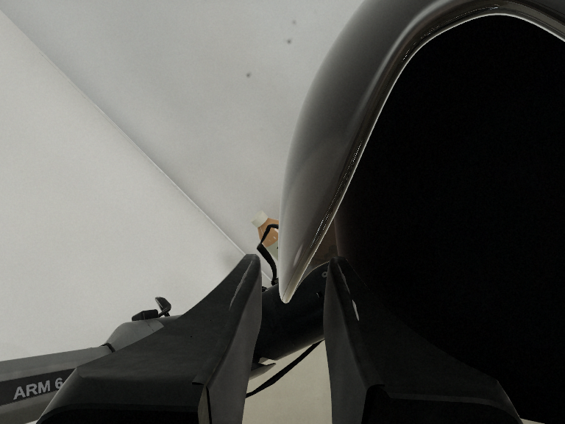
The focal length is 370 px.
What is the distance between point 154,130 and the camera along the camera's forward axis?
771 mm

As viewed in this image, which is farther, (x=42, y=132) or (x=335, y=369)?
(x=42, y=132)

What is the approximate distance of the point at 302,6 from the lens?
0.527 metres

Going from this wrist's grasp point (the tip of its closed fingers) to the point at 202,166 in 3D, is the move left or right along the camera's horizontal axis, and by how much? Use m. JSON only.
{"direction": "left", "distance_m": 0.169}

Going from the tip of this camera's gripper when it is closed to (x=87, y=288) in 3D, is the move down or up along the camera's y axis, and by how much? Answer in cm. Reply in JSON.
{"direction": "down", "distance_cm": 10.5}

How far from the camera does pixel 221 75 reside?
2.101ft

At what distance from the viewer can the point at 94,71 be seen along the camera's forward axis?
73.3 cm

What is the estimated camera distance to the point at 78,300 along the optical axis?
0.628m

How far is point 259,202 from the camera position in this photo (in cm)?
79.1

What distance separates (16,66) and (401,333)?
857mm

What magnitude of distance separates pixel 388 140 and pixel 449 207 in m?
0.030

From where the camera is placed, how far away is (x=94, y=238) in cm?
68.3

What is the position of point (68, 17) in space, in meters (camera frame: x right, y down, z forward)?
(-0.378, -0.344, 0.680)

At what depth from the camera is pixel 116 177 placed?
0.757 m

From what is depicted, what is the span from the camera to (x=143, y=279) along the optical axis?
2.350ft

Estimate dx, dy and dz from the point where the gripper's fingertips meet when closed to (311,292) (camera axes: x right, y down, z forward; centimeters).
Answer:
(1.8, 3.9, 16.0)

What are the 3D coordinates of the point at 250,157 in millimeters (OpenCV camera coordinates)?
(-61, -105, 726)

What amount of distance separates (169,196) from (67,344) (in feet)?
1.130

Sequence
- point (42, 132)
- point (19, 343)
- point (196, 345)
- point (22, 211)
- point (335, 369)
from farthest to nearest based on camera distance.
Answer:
point (42, 132)
point (22, 211)
point (19, 343)
point (335, 369)
point (196, 345)

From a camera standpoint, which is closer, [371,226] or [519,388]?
[519,388]

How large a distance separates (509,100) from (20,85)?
2.718 feet

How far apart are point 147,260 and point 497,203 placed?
72.6 cm

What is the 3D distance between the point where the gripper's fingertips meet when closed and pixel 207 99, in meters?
0.615

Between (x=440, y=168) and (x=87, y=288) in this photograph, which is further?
(x=87, y=288)

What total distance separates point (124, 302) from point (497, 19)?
2.311 ft

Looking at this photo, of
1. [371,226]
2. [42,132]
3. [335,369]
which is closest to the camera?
[335,369]

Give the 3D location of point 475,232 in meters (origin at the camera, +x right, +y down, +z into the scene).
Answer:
(0.048, 0.005, 0.090)
